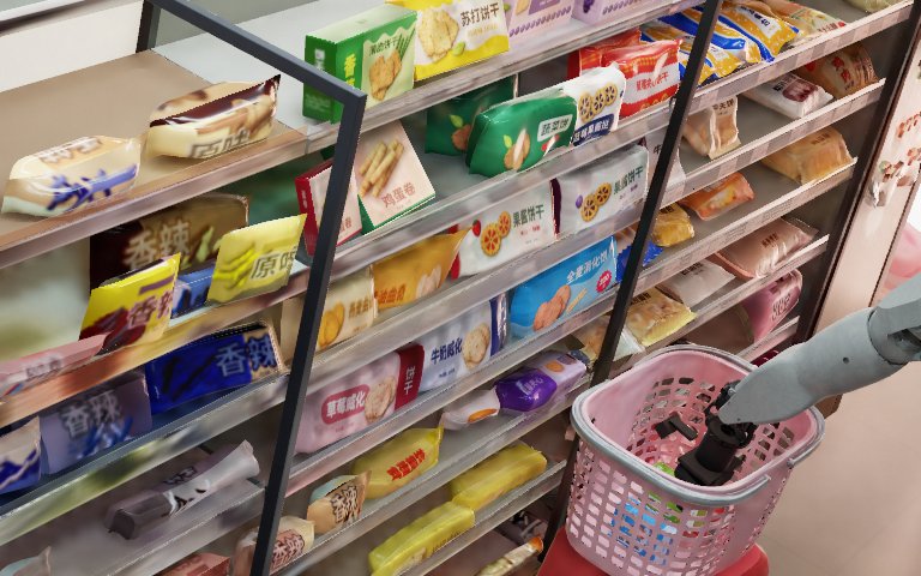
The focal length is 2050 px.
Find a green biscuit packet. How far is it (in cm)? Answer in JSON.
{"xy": [518, 127], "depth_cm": 290.4}
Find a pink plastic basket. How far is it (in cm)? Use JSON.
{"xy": [750, 504], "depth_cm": 320.0}
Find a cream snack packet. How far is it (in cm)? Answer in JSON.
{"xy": [41, 184], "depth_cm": 222.0}
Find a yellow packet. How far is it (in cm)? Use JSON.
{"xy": [262, 246], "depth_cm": 244.5}
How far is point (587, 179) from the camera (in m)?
3.187
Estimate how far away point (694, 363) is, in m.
3.422
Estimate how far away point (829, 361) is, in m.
2.989
